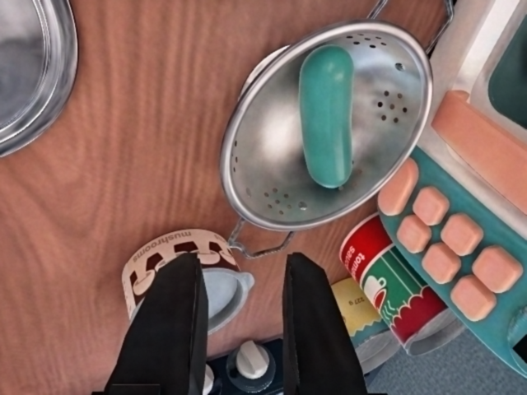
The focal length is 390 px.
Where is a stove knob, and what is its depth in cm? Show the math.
Location: (254, 355)
Opposite edges: (245, 376), (259, 345)
Apparent size = √((259 − 245)² + (376 − 345)²) = 34 px
Real size ≈ 2.8 cm
Distance = focal length × real size / apparent size = 390 × 2.8 / 34 = 32.1 cm
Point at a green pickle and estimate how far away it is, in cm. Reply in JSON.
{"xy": [324, 99], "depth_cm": 15.5}
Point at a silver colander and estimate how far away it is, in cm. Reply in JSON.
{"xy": [273, 120], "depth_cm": 18.2}
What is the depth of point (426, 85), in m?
0.164
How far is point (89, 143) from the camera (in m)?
0.162
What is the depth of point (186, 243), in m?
0.207
